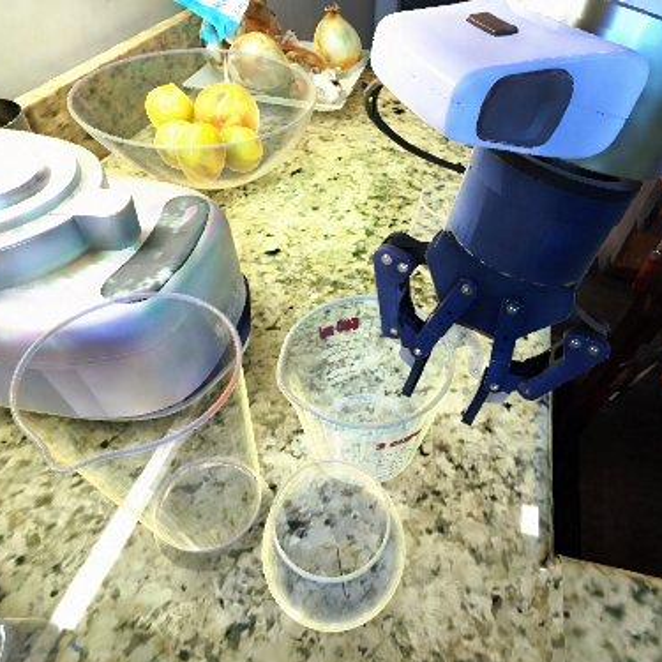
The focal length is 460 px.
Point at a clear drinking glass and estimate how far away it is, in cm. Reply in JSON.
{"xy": [346, 519], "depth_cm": 34.3}
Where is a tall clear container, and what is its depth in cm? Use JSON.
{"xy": [129, 419], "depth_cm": 29.2}
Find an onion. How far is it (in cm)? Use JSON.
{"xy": [343, 36], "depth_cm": 82.6}
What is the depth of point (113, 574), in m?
0.318
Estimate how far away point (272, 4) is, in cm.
109.0
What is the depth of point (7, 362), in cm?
31.2
